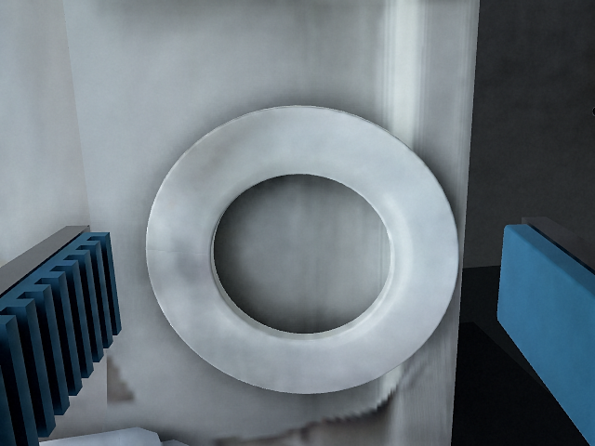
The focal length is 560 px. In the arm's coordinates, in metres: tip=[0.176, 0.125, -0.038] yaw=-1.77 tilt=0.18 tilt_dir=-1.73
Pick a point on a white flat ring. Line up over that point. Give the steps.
White flat ring: pixel (213, 320)
Spot straight below the gripper: (289, 244)
Error right in the image ≈ -0.015 m
Error up in the image ≈ -0.011 m
Image right, in the arm's axes = (cos(yaw), sin(yaw)) = (cos(-1.77), sin(-1.77)) = (-0.198, -0.980)
Image up, in the arm's axes = (-sin(yaw), cos(yaw)) = (0.980, -0.198)
Move = error right × image right + error up × image up = -0.015 × (-0.198, -0.980) + (-0.011) × (0.980, -0.198) = (-0.008, 0.017) m
Target = tip + move = (0.176, 0.125) + (-0.008, 0.017) = (0.168, 0.142) m
Distance to move = √((-0.008)² + 0.017²) = 0.019 m
Lined up to begin with (within 0.02 m)? 0.019 < 0.02, so yes
